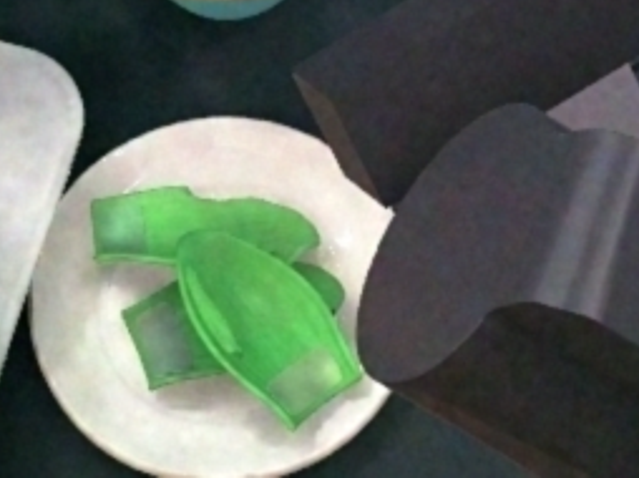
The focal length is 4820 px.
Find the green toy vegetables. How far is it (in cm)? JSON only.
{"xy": [275, 348], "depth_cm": 121.9}
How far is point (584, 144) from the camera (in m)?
0.845
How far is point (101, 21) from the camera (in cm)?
127.5
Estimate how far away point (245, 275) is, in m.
1.222
